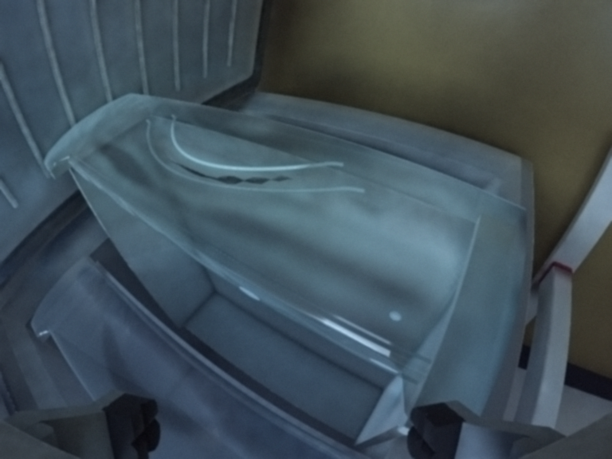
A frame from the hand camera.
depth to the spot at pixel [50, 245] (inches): 12.3
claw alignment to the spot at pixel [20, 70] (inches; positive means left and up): [9.1, 7.9]
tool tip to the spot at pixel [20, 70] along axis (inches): 2.5
